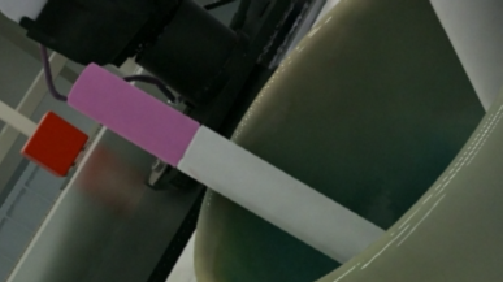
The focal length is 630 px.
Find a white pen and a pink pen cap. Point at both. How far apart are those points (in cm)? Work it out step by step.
White pen: pixel (312, 224), depth ≈ 14.9 cm
Pink pen cap: pixel (113, 113), depth ≈ 14.8 cm
Difference in the image plane ≈ 5.4 cm
Depth difference = 14.9 − 14.8 = 0.1 cm
Distance = √(difference in the image plane² + depth difference²) = √(5.4² + 0.1²) = 5.4 cm
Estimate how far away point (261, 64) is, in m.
0.49
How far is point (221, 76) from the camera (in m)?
0.45
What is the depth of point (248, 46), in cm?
45.9
